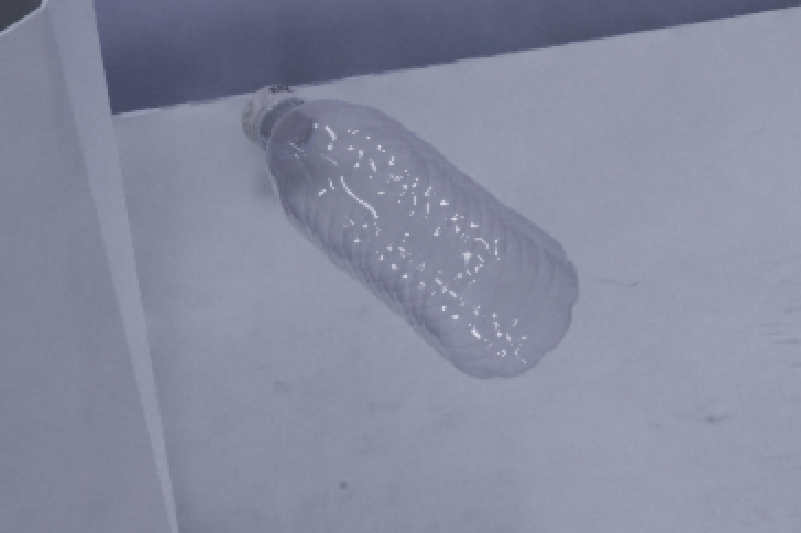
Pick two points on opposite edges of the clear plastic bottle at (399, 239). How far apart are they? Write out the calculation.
True size ≈ 6.3 cm
Edge pixels: (361, 286), (458, 169)
Size in pixels = sqrt((458 - 361)^2 + (286 - 169)^2) = 152 px
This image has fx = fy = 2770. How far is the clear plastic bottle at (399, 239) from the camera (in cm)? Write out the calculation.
Distance from the camera = focal length * true size / size in pixels = 2770 * 6.3 / 152 = 114.8 cm
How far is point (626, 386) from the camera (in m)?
1.109
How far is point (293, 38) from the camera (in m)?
1.374
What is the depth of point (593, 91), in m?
1.284
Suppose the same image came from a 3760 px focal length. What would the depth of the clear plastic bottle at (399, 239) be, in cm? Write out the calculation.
Distance from the camera = focal length * true size / size in pixels = 3760 * 6.3 / 152 = 155.8 cm
